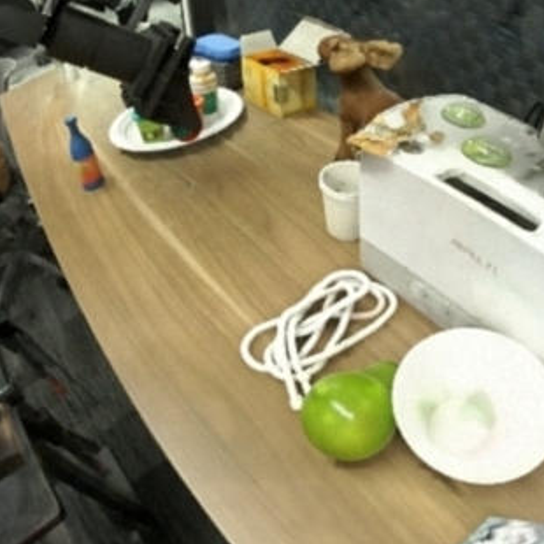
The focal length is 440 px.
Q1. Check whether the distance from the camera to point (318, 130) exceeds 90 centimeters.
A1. Nope

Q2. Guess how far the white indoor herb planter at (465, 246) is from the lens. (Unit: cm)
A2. 29.2

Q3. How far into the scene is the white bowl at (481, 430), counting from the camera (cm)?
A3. 29.8

